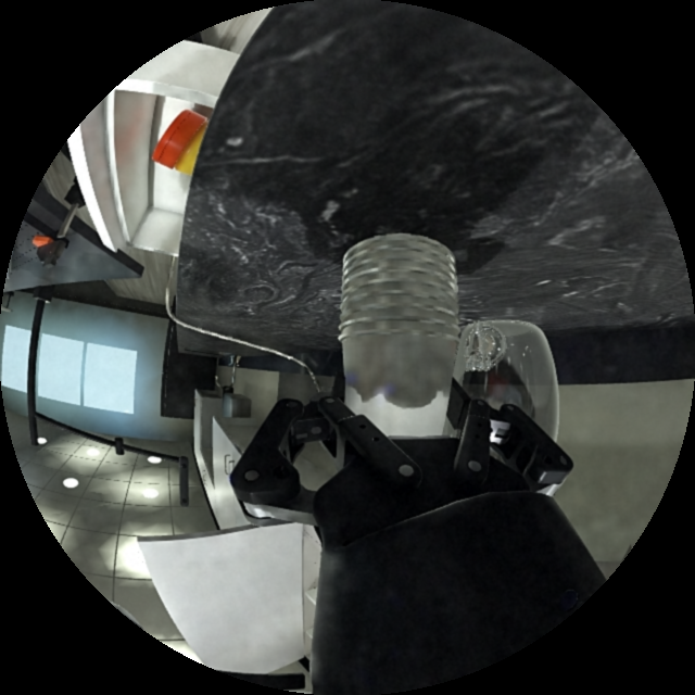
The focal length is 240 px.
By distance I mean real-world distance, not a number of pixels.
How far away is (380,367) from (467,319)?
11.52 inches

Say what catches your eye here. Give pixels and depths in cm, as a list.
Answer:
- cabinet door [243, 577]: 34.3 cm

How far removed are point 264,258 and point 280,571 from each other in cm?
70.3

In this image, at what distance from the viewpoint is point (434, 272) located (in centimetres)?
12.4

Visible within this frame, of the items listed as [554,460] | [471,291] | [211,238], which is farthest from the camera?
[471,291]

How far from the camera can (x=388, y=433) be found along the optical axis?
12.1cm

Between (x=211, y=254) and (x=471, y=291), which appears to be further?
(x=471, y=291)

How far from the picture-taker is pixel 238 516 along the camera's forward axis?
0.86 meters

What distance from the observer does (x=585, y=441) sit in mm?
291

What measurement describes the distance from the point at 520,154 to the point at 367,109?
0.07 meters

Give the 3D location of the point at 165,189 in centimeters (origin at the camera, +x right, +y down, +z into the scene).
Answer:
(-29.9, -26.0, 25.3)

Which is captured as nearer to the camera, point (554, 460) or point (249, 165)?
point (554, 460)

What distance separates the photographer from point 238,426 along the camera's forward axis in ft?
4.87

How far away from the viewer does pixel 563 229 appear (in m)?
0.10

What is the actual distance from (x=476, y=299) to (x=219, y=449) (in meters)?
1.45

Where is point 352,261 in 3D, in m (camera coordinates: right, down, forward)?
(0.003, -0.055, 0.146)

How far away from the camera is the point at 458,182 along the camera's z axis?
0.10 metres

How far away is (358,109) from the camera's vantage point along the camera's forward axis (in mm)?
63
